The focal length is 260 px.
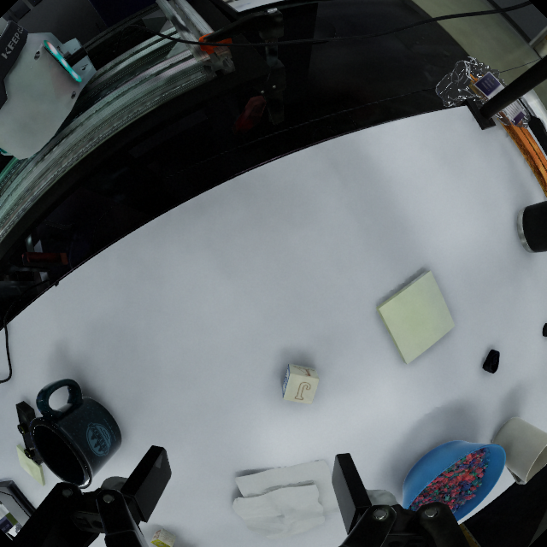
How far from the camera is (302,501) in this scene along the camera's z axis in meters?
0.251

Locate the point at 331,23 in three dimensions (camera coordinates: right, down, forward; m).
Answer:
(0.358, -1.553, 1.036)

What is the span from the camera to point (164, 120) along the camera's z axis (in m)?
0.255

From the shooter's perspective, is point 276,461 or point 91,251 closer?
point 276,461

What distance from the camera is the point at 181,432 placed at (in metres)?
0.261

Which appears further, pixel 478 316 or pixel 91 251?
pixel 91 251

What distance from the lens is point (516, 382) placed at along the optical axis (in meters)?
0.253

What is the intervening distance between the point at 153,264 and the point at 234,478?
0.281 metres

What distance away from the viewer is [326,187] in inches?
10.34

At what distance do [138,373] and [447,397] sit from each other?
38.9 cm

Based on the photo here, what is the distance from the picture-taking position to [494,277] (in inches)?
10.12

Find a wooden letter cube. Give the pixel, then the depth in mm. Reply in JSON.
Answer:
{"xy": [299, 378], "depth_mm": 230}

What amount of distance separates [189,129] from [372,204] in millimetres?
862

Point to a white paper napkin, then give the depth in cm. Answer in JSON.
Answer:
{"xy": [281, 508], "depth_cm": 24.9}

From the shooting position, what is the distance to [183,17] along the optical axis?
0.229 metres

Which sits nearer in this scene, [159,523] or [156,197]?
[159,523]

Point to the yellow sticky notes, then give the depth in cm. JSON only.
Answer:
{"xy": [408, 310], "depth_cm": 25.0}

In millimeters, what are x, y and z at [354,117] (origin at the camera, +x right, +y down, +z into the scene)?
(389, -750, 1043)

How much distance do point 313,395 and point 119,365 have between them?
23.0 centimetres

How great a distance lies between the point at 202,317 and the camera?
0.861ft
